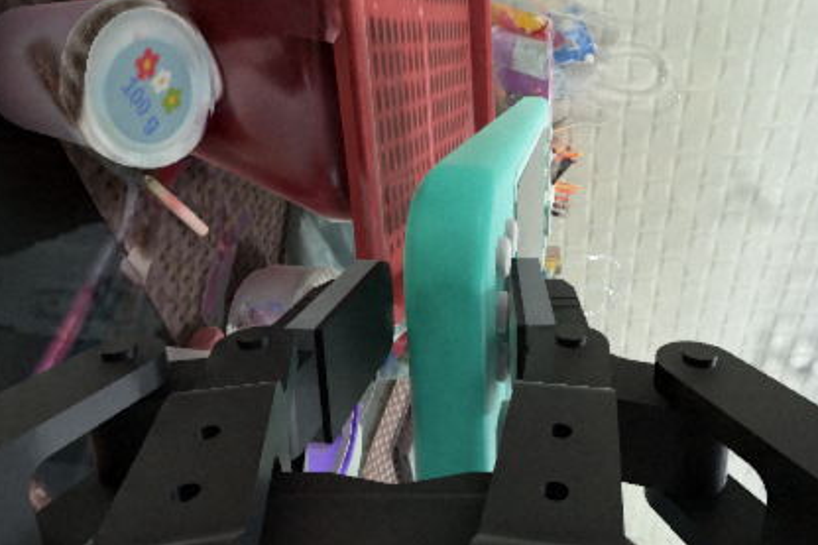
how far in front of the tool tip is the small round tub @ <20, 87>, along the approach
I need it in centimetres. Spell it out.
Eight centimetres
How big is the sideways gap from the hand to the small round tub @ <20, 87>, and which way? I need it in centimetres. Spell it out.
Left by fifteen centimetres
